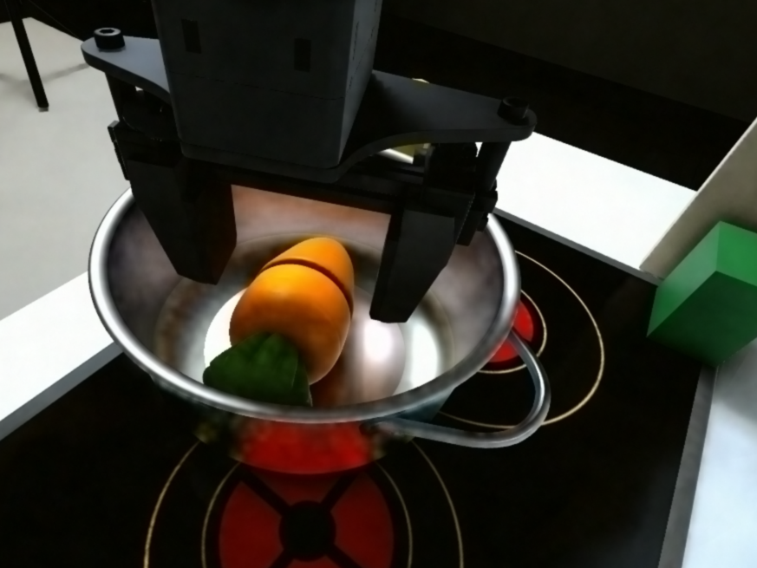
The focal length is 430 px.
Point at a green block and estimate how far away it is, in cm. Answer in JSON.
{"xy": [719, 323], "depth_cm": 16.4}
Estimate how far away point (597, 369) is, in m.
0.170
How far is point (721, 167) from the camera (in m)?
0.175
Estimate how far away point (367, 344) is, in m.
0.168
